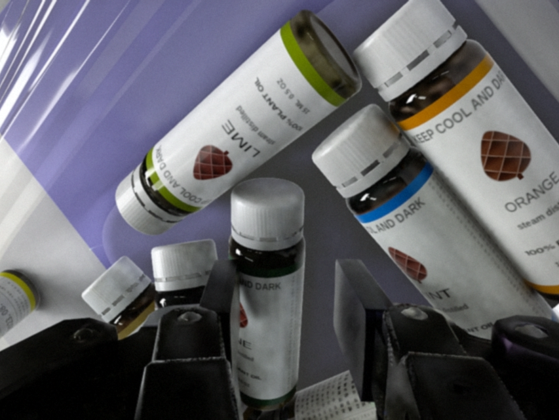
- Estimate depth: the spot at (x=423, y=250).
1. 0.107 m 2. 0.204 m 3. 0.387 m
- 1
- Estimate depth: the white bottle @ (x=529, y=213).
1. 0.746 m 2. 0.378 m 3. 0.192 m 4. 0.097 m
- 4
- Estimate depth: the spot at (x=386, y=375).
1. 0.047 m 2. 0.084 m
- 2
